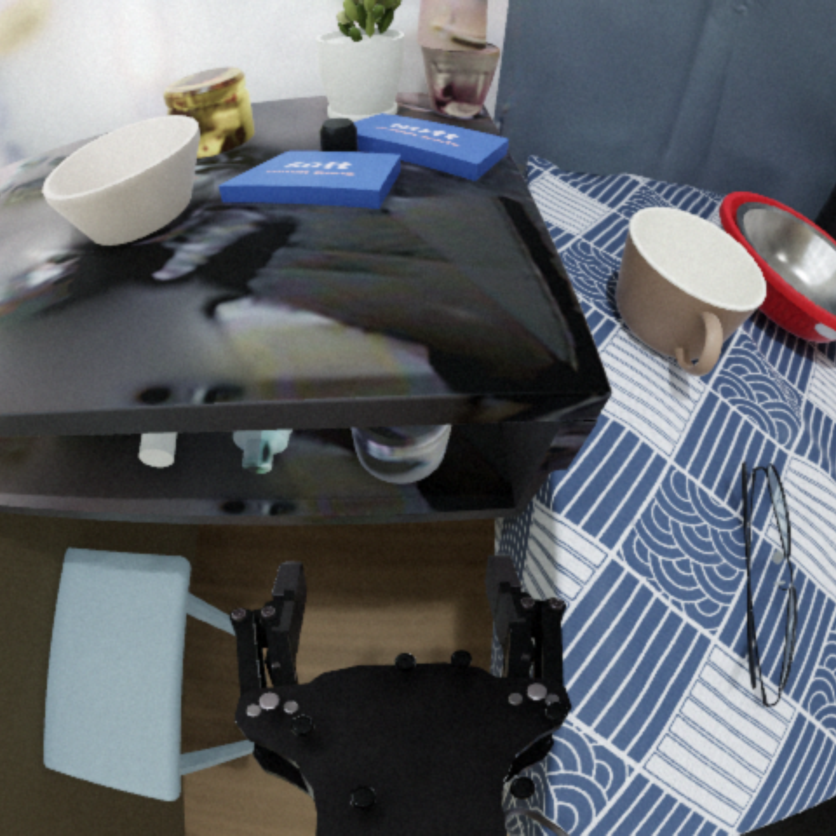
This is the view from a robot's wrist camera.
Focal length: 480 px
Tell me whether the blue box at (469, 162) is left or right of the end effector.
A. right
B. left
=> A.
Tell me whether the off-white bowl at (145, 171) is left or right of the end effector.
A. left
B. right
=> A.
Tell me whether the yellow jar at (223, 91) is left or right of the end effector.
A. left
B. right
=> A.
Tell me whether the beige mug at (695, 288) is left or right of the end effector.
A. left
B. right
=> B.
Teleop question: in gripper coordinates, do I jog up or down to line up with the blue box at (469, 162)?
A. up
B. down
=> A.
